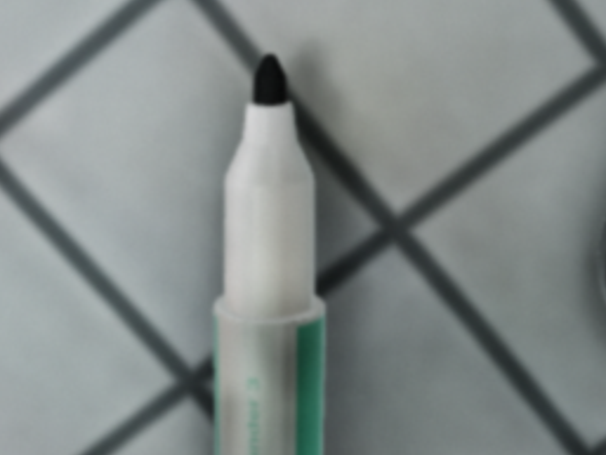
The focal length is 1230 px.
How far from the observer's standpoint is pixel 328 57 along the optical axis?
0.169 meters

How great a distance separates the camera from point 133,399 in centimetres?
18.2

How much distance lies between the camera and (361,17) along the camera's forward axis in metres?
0.168

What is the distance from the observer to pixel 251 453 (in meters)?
0.169

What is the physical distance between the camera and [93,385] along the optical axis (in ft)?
0.594

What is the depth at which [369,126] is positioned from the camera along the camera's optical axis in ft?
0.565

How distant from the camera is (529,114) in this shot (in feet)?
0.566

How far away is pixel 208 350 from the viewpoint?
0.180 m

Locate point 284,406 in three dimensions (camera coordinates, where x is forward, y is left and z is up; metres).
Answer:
(0.167, 0.003, -0.024)

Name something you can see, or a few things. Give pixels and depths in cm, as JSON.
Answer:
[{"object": "marker", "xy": [272, 333], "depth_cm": 16.3}]
